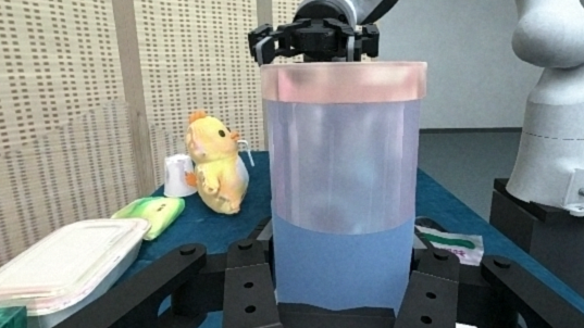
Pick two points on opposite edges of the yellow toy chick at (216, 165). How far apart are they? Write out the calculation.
Real size ≈ 18.2 cm
Edge pixels: (216, 211), (218, 119)
Size in pixels = √((218 − 216)² + (211 − 119)²) = 92 px
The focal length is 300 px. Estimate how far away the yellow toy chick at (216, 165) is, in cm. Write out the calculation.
Depth = focal length × real size / size in pixels = 300 × 18.2 / 92 = 59.3 cm
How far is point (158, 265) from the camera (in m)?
0.09
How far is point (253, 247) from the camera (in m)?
0.10
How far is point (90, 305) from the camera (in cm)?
7.5
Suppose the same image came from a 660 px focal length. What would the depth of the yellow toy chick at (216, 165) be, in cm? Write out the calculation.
Depth = focal length × real size / size in pixels = 660 × 18.2 / 92 = 130.6 cm
